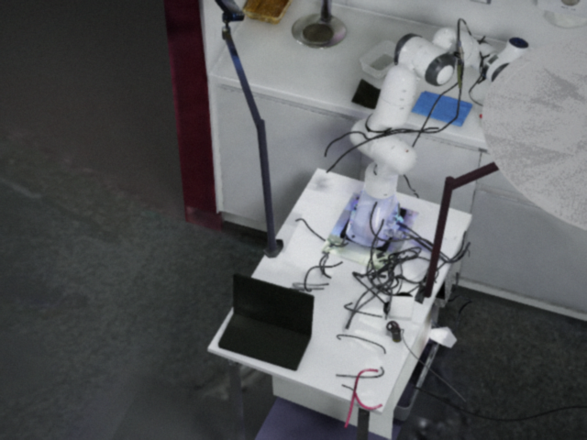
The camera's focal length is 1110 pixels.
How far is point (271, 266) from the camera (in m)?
3.813
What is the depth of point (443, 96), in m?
4.160
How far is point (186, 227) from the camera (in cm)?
493.0
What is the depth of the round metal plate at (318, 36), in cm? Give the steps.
True span ≈ 12.0 cm
Edge pixels: (302, 33), (332, 33)
Apparent span = 332 − 302 = 30 px
Depth = focal length × true span ÷ apparent span = 1110 × 12.0 ÷ 30 = 444.0 cm
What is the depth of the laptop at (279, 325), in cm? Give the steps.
True span ≈ 27.3 cm
Edge pixels: (233, 312), (311, 335)
Apparent span = √((311 − 233)² + (335 − 312)²) = 81 px
Depth = focal length × true span ÷ apparent span = 1110 × 27.3 ÷ 81 = 374.1 cm
